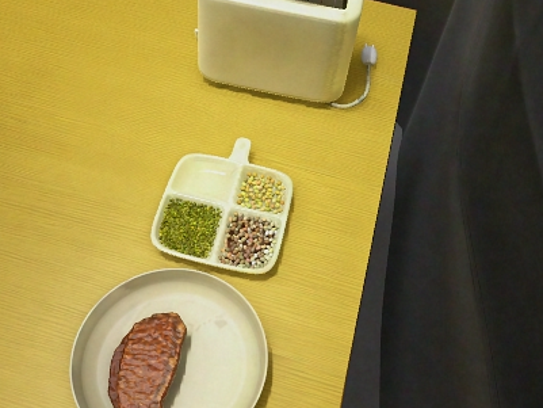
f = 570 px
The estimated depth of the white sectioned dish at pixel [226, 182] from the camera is 78.2 cm.
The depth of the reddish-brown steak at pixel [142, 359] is 61.1 cm.
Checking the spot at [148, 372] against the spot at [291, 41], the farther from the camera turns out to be the spot at [291, 41].
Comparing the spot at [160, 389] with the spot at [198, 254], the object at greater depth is the spot at [198, 254].
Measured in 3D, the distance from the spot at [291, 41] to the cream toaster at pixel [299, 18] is 4.0 cm.
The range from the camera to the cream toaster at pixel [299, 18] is 74.6 cm.
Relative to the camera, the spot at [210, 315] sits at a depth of 67.9 cm.
